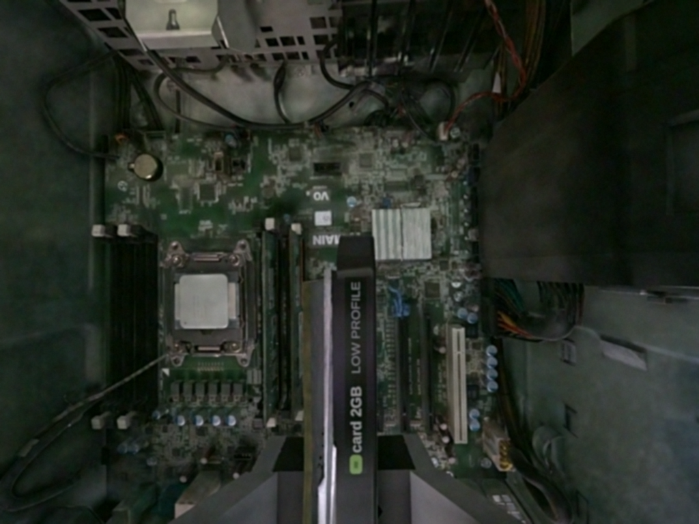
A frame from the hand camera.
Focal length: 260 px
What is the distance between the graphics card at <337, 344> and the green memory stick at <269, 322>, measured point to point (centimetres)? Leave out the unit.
14.3
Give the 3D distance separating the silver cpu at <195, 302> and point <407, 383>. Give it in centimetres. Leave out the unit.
17.5
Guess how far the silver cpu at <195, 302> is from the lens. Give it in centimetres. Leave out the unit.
20.0
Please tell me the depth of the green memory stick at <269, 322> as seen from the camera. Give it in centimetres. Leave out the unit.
18.5
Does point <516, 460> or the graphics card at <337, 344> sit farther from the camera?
point <516, 460>
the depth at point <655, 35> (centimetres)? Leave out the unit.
8.5
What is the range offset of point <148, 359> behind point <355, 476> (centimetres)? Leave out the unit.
15.3
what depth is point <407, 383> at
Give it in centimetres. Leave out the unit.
19.4
